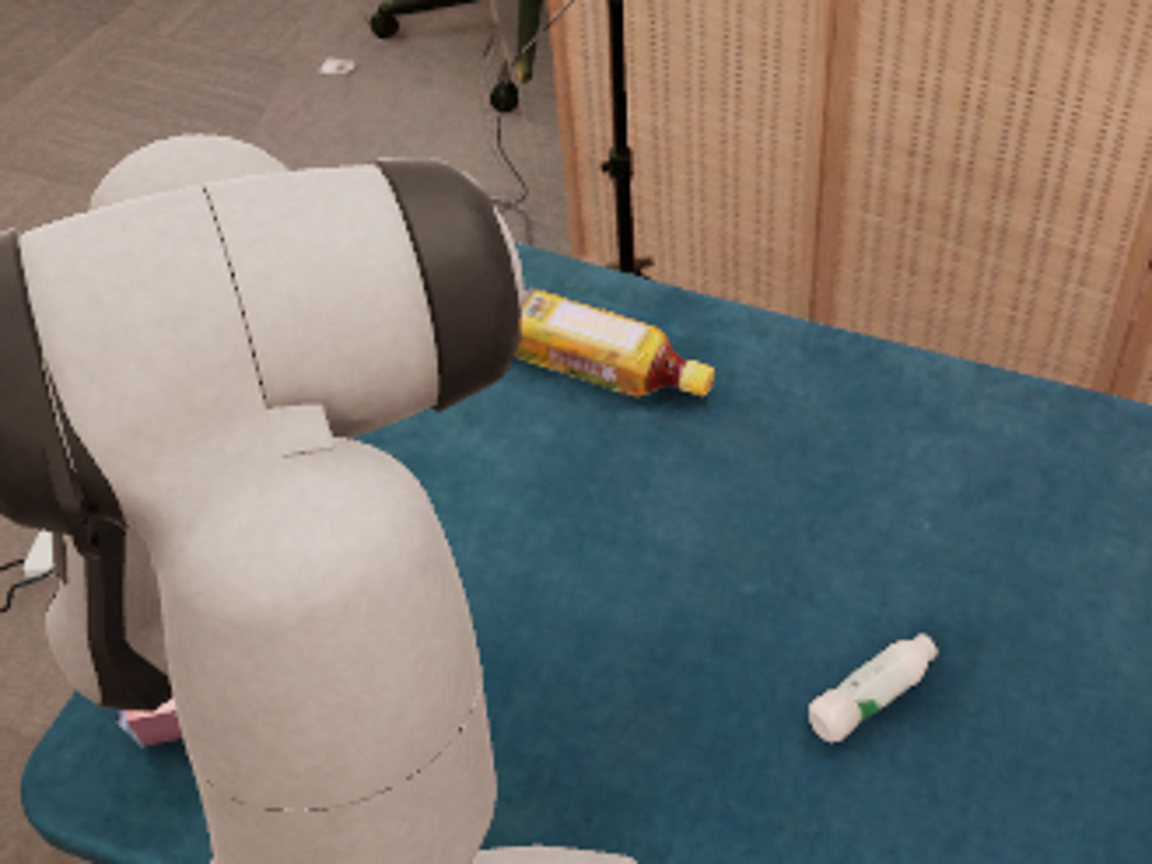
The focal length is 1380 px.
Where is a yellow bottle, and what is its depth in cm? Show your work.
Location: (572, 334)
Endpoints: (586, 380), (609, 311)
Apparent span = sqrt((609 - 586)^2 + (380 - 311)^2) = 73 px
Real span ≈ 7.1 cm
Distance from the camera = focal length * real span / apparent span = 1380 * 7.1 / 73 = 134.2 cm
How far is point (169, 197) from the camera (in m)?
0.502
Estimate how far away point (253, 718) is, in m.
0.466
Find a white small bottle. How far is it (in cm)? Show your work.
Location: (884, 673)
Endpoints: (816, 728), (923, 649)
Apparent span = sqrt((923 - 816)^2 + (728 - 649)^2) = 133 px
Real span ≈ 11.0 cm
Distance from the camera = focal length * real span / apparent span = 1380 * 11.0 / 133 = 114.1 cm
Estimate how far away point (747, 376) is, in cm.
138.7
